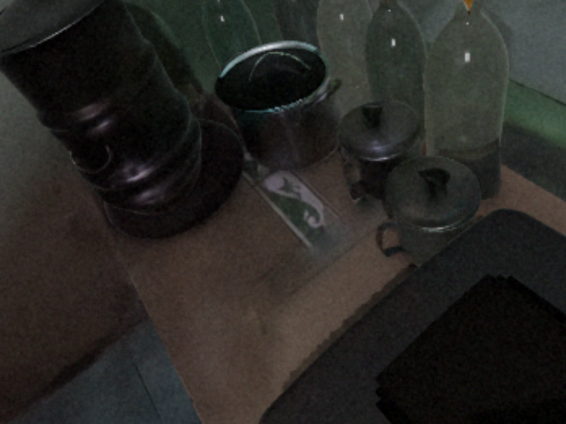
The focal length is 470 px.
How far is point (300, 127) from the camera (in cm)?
76.4
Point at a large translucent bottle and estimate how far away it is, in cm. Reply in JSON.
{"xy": [465, 62], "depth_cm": 54.1}
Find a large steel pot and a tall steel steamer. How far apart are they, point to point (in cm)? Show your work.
Large steel pot: pixel (280, 143), depth ~ 78.6 cm
Tall steel steamer: pixel (117, 90), depth ~ 65.9 cm
Offset in the image plane ~ 24.3 cm
Depth offset = 78.6 - 65.9 = 12.7 cm
Distance = sqrt(offset in the image plane**2 + depth offset**2) = sqrt(24.3**2 + 12.7**2) = 27.4 cm
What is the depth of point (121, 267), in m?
1.188
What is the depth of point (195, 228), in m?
0.815
